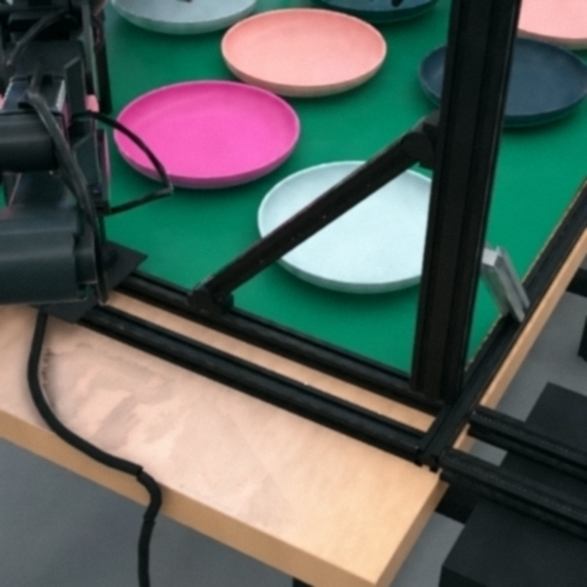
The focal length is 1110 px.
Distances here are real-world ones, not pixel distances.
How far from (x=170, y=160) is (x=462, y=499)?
1.643 ft

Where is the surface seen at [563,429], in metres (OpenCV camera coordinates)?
(0.219, 0.110, 0.903)

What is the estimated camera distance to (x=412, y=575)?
5.563 feet

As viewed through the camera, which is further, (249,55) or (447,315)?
(249,55)

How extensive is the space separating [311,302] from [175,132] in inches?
12.50

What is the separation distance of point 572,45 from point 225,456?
766mm

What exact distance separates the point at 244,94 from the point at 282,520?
588mm

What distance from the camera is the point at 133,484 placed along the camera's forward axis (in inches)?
34.42

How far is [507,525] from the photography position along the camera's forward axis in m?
0.827

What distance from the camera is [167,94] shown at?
125.5 cm

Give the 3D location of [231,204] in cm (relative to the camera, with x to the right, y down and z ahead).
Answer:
(-6.3, -9.0, 113.4)

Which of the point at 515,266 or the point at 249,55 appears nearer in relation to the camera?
the point at 515,266

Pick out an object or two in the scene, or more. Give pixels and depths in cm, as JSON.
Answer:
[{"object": "salmon pink plate", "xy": [277, 56], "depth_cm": 136.9}, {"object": "magenta plate", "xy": [208, 155], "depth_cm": 119.4}]

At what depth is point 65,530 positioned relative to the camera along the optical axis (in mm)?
1752

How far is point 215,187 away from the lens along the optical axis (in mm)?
1131

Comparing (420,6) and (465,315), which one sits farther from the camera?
(420,6)

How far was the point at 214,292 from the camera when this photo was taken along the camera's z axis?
0.966 meters

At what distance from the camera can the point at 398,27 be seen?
1.447 meters
